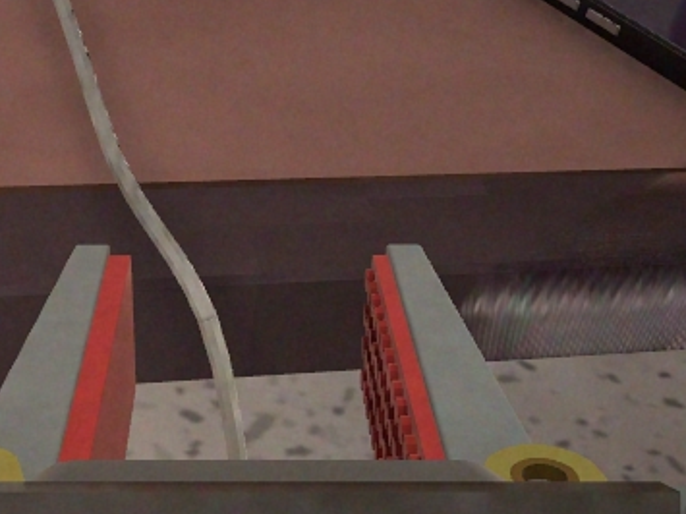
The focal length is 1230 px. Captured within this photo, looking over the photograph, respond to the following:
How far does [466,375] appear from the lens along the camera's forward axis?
13.7cm

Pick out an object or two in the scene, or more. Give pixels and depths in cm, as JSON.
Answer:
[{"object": "charger cable", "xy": [76, 49], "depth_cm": 27.7}]

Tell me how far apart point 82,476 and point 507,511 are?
2.0cm

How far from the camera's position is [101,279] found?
0.158 meters

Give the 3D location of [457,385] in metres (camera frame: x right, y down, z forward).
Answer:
(0.012, 0.014, 0.135)

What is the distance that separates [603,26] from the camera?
12.69 inches

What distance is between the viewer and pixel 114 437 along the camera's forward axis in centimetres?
14.5

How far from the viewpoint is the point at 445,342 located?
144mm

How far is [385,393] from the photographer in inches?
5.83

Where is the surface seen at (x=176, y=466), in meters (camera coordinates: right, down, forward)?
(-0.008, 0.010, 0.056)

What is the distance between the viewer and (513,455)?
0.372ft

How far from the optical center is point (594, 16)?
32.4 cm

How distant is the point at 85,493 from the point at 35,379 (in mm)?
95
